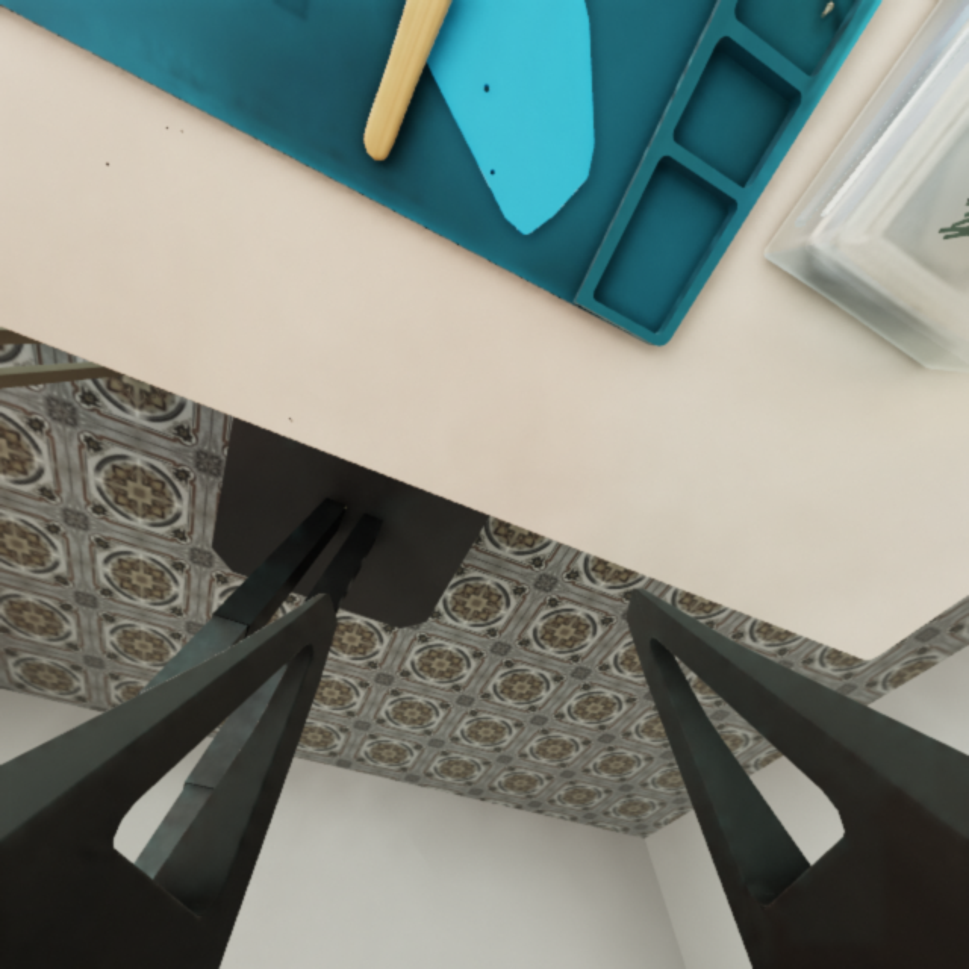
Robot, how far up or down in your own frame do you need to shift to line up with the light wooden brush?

16.5 cm up

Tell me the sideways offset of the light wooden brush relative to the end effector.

2.6 cm left

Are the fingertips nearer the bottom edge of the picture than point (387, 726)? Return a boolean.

False

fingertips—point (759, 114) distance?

20.9 cm

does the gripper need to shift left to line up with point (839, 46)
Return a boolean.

False

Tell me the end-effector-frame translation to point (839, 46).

12.4 cm right; 17.2 cm up; 8.1 cm forward

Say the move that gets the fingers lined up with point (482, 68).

0.1 cm right; 16.9 cm up

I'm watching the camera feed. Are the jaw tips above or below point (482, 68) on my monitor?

Below

